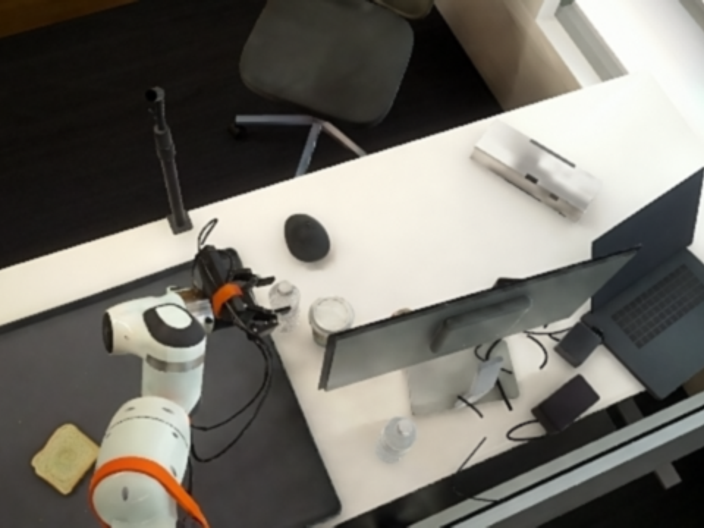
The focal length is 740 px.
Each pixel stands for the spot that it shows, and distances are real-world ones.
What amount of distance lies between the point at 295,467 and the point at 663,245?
964mm

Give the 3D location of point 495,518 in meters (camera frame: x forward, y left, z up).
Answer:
(1.603, -0.310, -0.551)

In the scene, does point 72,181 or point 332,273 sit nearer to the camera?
point 332,273

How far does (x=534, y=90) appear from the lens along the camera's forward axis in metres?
2.617

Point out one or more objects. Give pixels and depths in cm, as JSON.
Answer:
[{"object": "black box", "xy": [575, 401], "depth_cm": 151.8}, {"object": "monitor", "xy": [495, 313], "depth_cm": 123.3}, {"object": "chair", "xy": [345, 62], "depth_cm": 224.6}, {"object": "open laptop", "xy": [675, 304], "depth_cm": 169.3}, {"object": "long box", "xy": [536, 179], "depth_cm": 175.5}]

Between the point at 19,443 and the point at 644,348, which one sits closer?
the point at 19,443

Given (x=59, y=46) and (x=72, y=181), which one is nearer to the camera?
(x=72, y=181)

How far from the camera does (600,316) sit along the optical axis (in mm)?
1660

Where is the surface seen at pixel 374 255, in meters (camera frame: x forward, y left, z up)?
(1.684, -0.052, 0.018)

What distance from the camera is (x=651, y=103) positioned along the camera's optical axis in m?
1.966

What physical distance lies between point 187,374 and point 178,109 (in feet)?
5.761

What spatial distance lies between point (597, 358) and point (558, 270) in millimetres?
495

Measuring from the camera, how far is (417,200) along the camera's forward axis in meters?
1.761

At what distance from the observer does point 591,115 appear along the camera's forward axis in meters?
1.928

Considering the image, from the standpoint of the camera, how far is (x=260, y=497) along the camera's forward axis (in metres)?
1.425

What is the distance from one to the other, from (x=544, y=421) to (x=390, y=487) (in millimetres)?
346

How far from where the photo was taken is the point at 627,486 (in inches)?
89.19

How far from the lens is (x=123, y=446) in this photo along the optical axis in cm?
87.0
